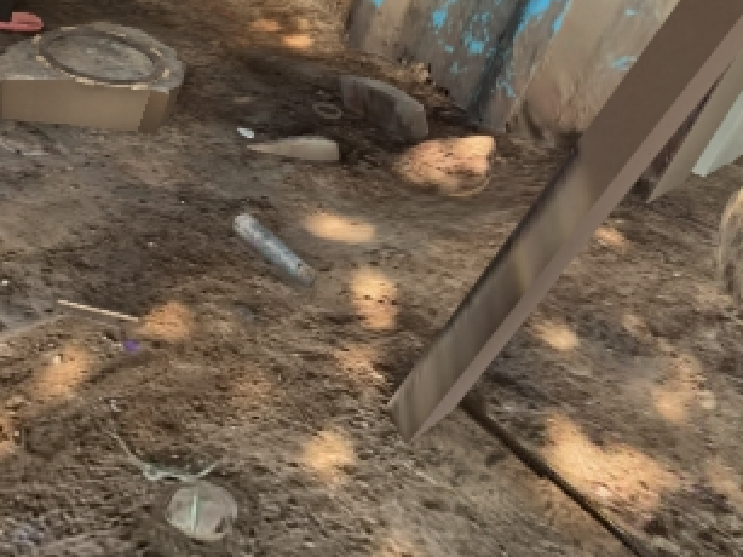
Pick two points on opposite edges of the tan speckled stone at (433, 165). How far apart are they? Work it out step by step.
True size ≈ 8.9 cm
Edge pixels: (401, 165), (491, 165)
Apparent size = 491 - 401 = 90 px
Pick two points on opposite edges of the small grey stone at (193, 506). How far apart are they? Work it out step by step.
True size ≈ 3.8 cm
Edge pixels: (169, 494), (232, 525)
Apparent size = sqrt((232 - 169)^2 + (525 - 494)^2) = 70 px
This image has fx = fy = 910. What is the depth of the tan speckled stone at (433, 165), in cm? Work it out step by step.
Depth = focal length * true size / apparent size = 910 * 8.9 / 90 = 90.0 cm
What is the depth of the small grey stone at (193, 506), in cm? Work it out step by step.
Depth = focal length * true size / apparent size = 910 * 3.8 / 70 = 49.4 cm
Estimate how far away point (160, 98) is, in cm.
80.7
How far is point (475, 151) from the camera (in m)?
0.93
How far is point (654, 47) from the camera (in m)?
0.42
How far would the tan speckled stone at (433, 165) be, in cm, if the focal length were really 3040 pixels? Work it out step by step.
Depth = focal length * true size / apparent size = 3040 * 8.9 / 90 = 300.6 cm
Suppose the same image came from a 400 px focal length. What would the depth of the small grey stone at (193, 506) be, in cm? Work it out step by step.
Depth = focal length * true size / apparent size = 400 * 3.8 / 70 = 21.7 cm
